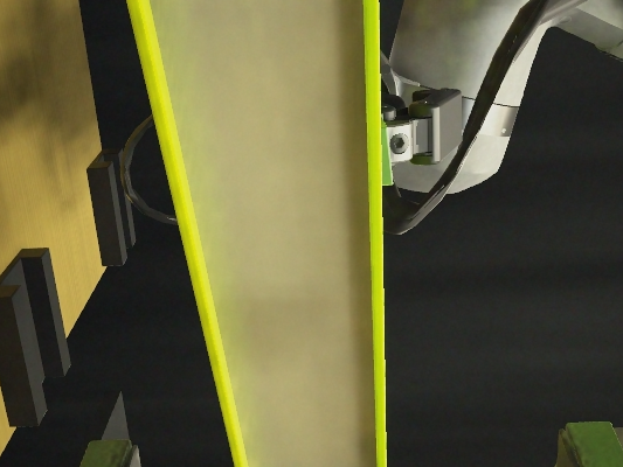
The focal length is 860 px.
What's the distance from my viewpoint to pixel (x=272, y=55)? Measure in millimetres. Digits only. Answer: 147
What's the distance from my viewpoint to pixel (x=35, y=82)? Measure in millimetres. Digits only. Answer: 502
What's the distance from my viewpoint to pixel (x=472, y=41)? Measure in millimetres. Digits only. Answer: 548
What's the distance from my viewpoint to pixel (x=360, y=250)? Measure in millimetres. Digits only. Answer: 178
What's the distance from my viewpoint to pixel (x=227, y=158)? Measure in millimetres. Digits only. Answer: 162
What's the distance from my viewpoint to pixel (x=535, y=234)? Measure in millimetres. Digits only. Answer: 1229
